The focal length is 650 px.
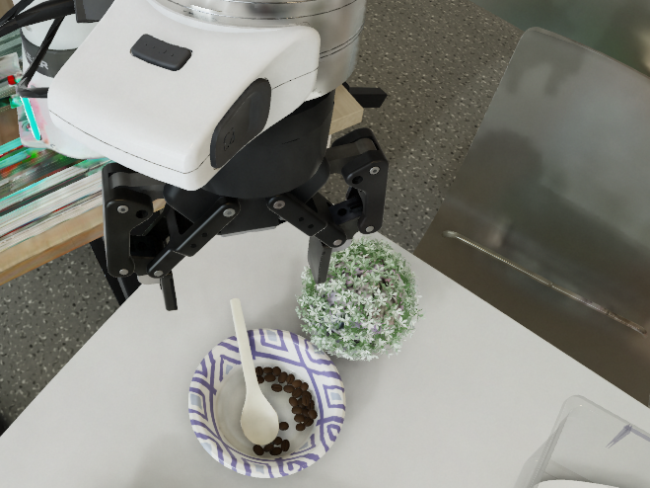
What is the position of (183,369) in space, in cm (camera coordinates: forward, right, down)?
(64.2, -14.5, 12.9)

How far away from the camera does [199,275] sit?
27.62 inches

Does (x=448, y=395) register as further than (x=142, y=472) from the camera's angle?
Yes

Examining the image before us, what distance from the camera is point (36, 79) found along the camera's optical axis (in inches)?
22.87

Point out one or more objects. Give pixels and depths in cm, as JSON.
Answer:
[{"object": "green potted plant", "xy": [373, 284], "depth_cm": 59.1}, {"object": "white spoon", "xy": [260, 413], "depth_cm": 61.8}, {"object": "patterned bowl", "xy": [216, 416], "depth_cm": 61.4}]

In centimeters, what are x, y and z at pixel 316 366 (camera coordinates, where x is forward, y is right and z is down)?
(62.9, -0.9, 12.0)

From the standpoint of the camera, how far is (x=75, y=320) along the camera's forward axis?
142.7 centimetres

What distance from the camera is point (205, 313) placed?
678 mm

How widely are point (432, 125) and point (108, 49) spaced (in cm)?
171.8

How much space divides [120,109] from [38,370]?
1344 mm

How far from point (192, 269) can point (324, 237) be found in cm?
38.3

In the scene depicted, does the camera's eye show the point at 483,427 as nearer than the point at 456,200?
Yes

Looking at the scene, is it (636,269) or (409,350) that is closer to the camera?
(409,350)

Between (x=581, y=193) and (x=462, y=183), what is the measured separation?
21.1 cm

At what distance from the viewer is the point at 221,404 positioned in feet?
2.049

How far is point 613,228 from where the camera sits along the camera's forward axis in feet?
3.416

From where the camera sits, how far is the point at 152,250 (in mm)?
333

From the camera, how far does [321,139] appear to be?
27.5 centimetres
